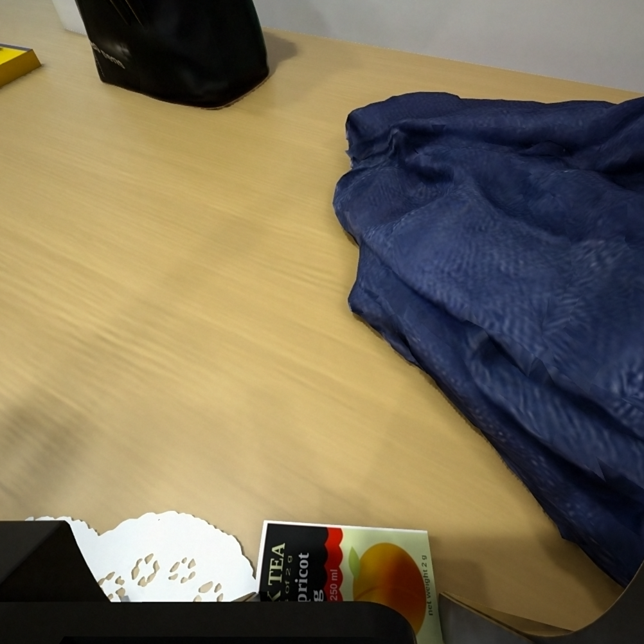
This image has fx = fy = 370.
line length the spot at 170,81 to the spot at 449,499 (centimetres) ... 48.1
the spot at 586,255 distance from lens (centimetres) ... 18.1
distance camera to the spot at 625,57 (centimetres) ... 43.7
